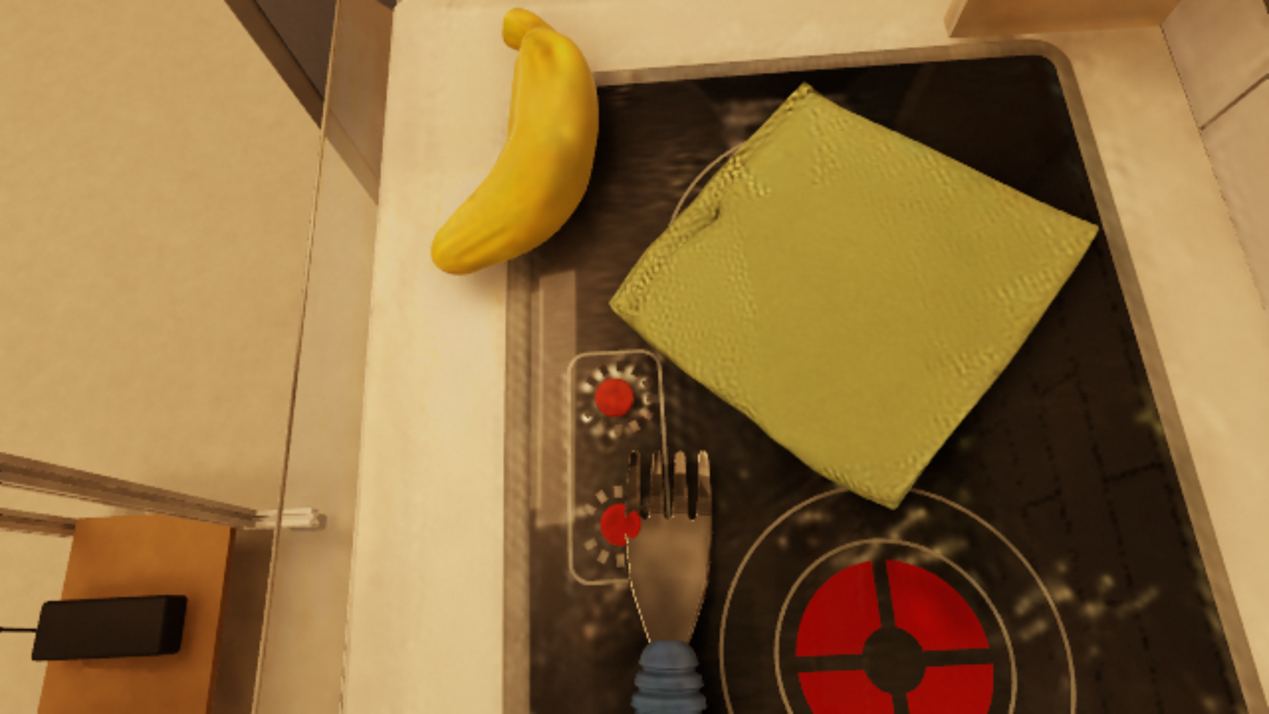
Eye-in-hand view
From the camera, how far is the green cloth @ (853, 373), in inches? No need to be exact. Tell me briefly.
Measured from the camera, the green cloth @ (853, 373) is 8 inches away.
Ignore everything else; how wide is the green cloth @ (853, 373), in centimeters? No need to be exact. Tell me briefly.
Measured across, the green cloth @ (853, 373) comes to 11 centimeters.
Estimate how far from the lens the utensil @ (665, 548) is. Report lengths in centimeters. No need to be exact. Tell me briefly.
Along the camera's viewing axis, the utensil @ (665, 548) is 20 centimeters out.
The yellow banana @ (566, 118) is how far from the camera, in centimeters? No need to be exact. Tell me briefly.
The yellow banana @ (566, 118) sits 22 centimeters from the camera.
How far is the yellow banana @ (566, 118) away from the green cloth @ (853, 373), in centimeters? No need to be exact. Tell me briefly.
The distance from the yellow banana @ (566, 118) to the green cloth @ (853, 373) is 12 centimeters.
